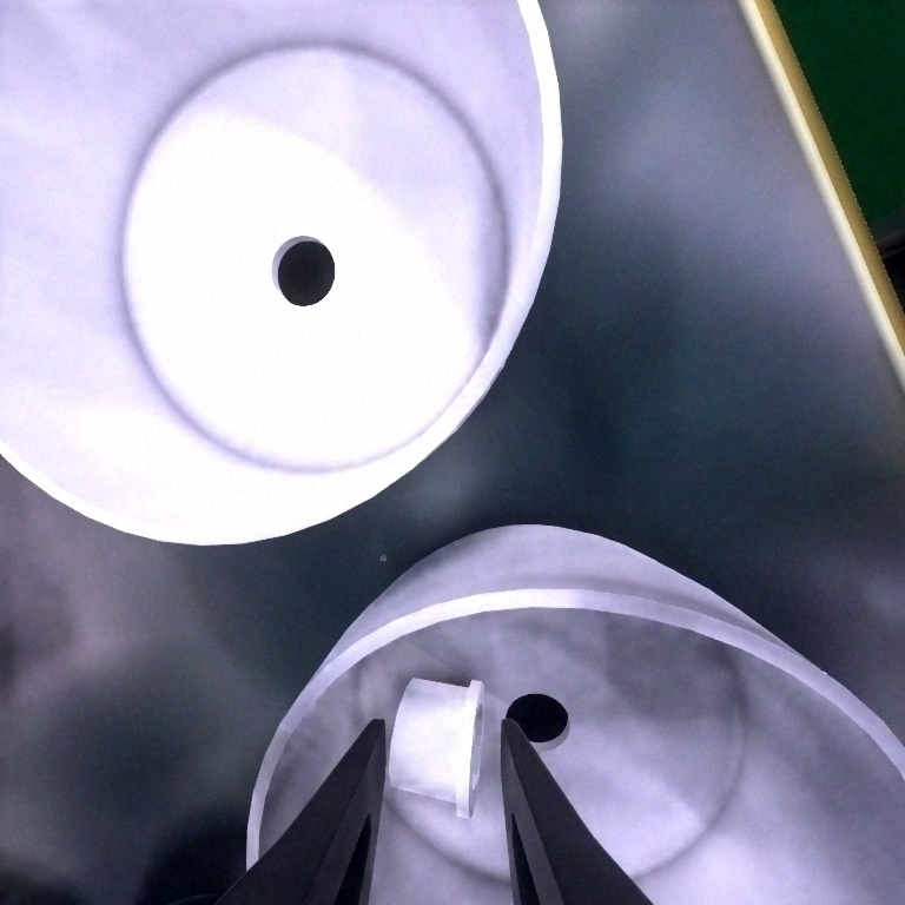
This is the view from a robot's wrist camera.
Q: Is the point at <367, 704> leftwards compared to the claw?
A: yes
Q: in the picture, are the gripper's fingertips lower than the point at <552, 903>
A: no
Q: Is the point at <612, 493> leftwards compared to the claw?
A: no
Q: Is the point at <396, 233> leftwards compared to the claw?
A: yes
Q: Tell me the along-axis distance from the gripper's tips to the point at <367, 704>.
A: 1.3 centimetres
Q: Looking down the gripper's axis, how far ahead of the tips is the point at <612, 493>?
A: 2.6 centimetres
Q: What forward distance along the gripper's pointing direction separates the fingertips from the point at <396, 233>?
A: 1.4 centimetres
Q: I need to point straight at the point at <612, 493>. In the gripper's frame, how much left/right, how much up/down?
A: right 4.8 centimetres, up 5.3 centimetres
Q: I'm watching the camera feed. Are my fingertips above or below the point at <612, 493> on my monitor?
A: below
